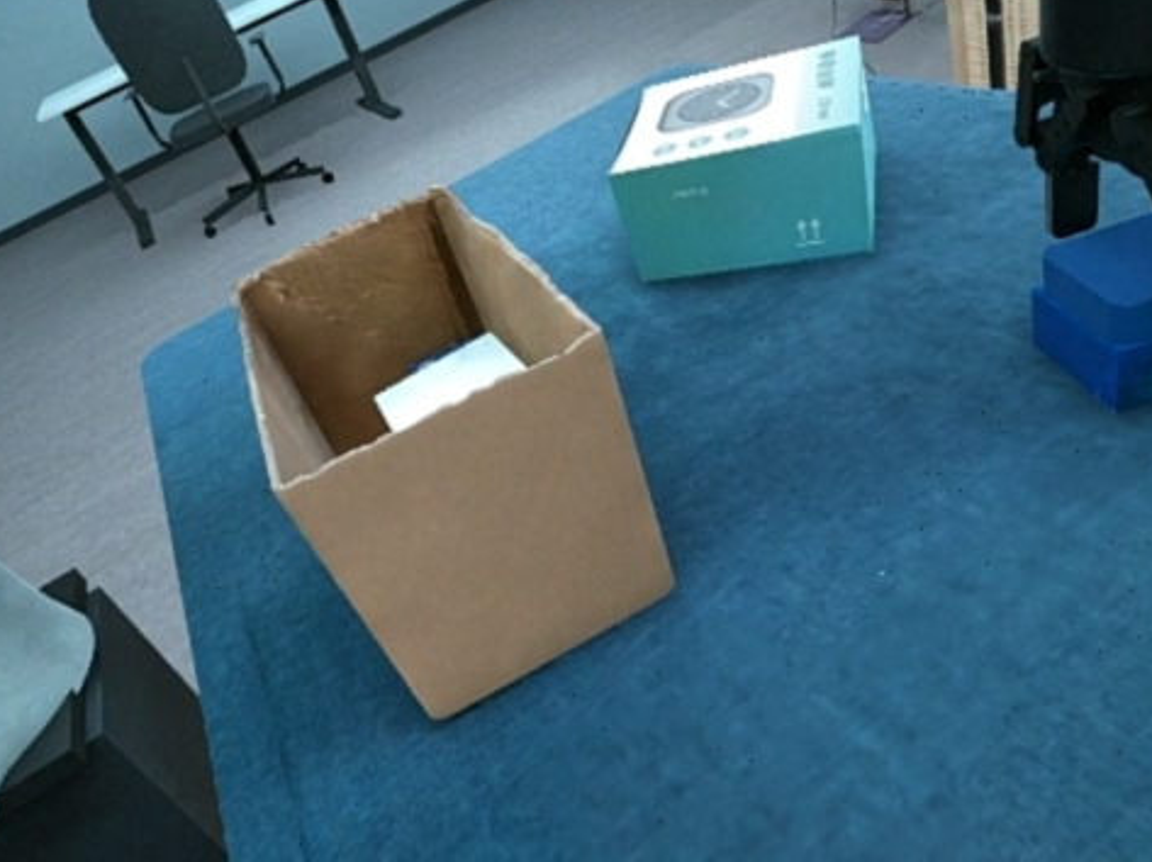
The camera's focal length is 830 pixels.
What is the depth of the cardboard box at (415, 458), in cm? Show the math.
Real size ≈ 14.1 cm
Edges: (297, 523), (608, 353)
Apparent size = sqrt((608 - 297)^2 + (523 - 353)^2) = 354 px
Depth = focal length * real size / apparent size = 830 * 14.1 / 354 = 33.1 cm
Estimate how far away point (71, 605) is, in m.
0.564
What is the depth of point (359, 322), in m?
0.555
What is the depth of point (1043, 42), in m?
0.348
